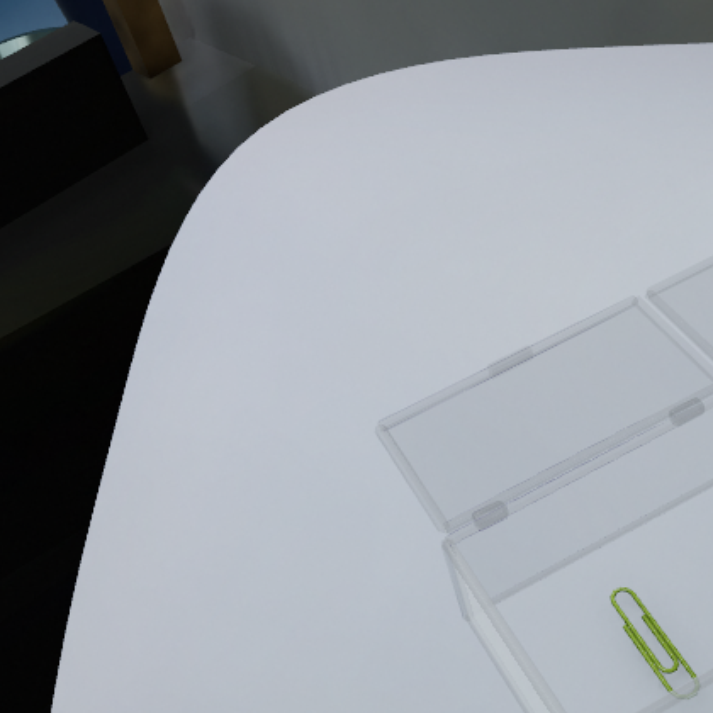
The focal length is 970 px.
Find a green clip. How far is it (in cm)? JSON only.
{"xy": [662, 635], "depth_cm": 22.7}
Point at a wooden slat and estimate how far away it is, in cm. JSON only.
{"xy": [141, 19], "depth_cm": 119.1}
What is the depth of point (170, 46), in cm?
123.2
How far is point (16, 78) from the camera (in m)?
0.999
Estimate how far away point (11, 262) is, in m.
1.013
